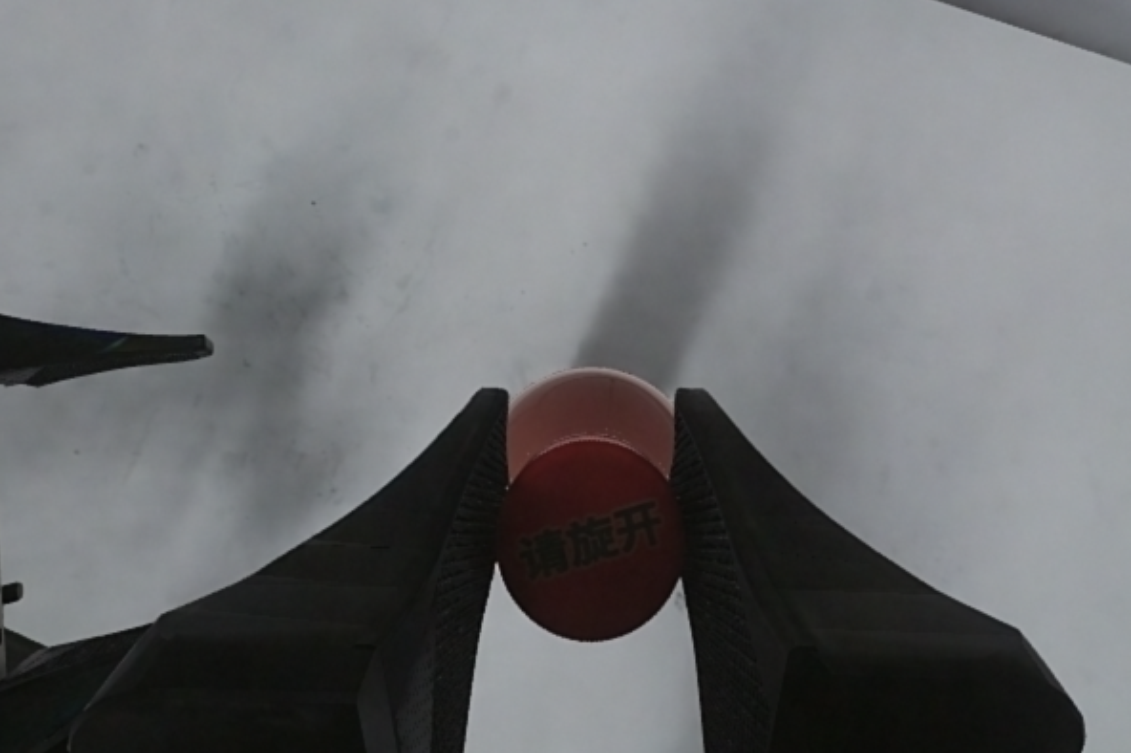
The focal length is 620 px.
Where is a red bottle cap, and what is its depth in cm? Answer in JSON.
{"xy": [600, 541], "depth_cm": 9.5}
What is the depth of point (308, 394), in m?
0.385
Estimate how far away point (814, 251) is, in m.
0.391
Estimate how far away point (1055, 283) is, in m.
0.385
